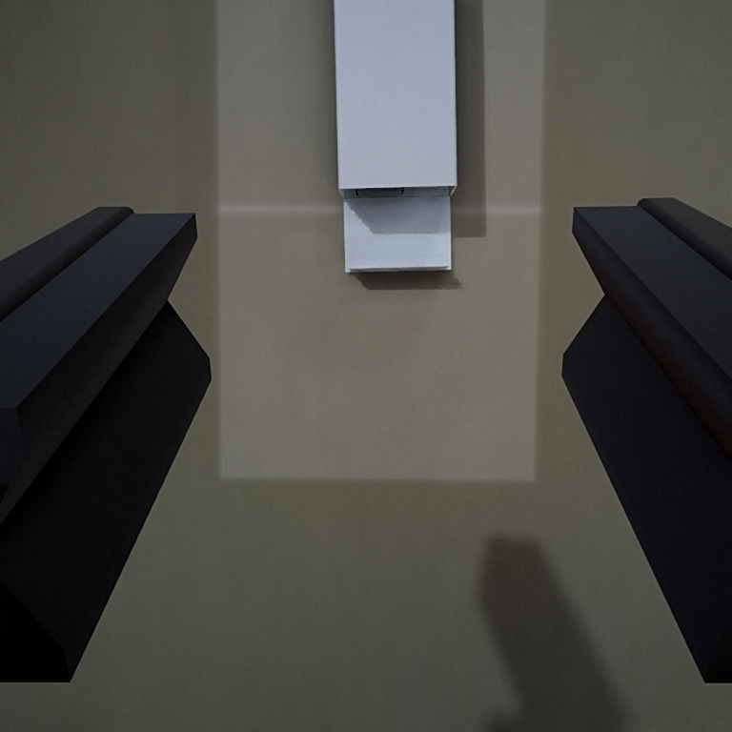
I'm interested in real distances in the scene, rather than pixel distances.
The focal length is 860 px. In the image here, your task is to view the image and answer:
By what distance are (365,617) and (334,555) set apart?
0.020m

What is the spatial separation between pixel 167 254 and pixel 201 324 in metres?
0.154

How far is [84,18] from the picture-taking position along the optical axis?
0.770 ft

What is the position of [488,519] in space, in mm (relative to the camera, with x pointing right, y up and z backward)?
(35, -43, -244)

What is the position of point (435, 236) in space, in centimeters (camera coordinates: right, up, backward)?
(1.9, 3.5, -23.5)

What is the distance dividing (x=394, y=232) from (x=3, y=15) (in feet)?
0.399

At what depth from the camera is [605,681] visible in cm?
24.7

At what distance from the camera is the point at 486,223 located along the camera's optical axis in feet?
0.777

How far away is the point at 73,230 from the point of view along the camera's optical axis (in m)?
0.091

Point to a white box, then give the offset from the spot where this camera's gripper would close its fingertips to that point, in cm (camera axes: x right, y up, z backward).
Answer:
(408, 152), offset (0.8, 4.4, -10.7)

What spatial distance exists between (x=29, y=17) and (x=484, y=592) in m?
0.203

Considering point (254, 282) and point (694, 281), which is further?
point (254, 282)

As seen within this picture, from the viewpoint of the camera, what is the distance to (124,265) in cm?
8.2

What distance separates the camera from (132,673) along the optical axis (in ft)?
0.818

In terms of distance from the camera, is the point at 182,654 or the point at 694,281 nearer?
the point at 694,281

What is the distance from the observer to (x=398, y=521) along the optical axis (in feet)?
0.801

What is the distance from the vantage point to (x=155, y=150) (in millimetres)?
237

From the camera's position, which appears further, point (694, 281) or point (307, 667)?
point (307, 667)
